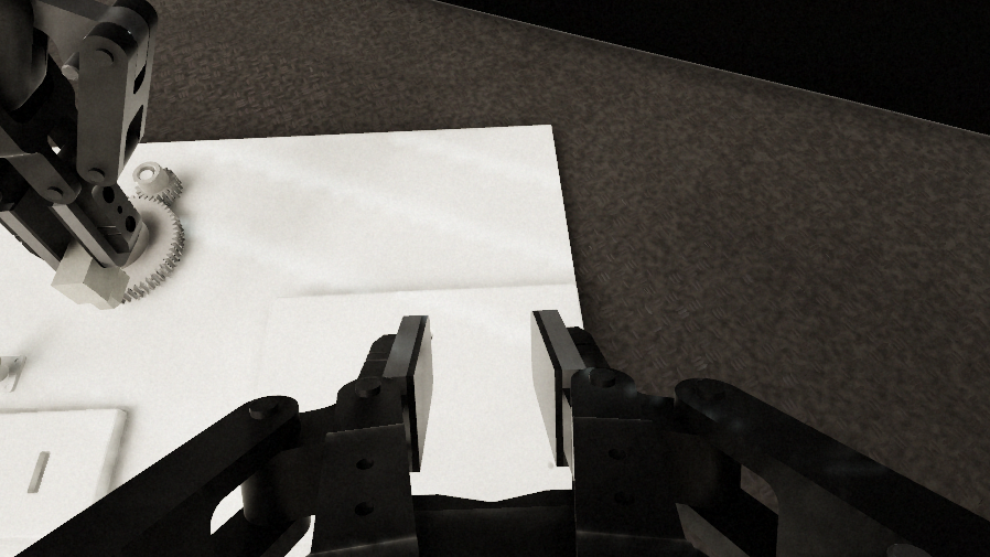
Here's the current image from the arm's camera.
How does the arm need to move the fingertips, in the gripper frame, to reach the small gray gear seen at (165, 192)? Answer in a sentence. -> Getting the fingertips onto the small gray gear seen at (165, 192) requires moving 6.7 inches left, 0.6 inches up and 6.9 inches forward.
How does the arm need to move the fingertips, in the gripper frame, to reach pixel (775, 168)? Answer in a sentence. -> Getting the fingertips onto pixel (775, 168) requires moving 7.0 inches right, 1.0 inches up and 7.7 inches forward.
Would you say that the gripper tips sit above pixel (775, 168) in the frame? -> No.
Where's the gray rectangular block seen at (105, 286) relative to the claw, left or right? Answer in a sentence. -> To reach the gray rectangular block seen at (105, 286), the hand has to go left.
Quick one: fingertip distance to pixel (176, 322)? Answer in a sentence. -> Pixel (176, 322) sits 8.1 inches from the gripper's fingertips.
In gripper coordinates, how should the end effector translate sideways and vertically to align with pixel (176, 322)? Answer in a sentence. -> In the tool frame, pointing the fingers straight at pixel (176, 322) calls for a shift of 5.9 inches left and 1.8 inches down.
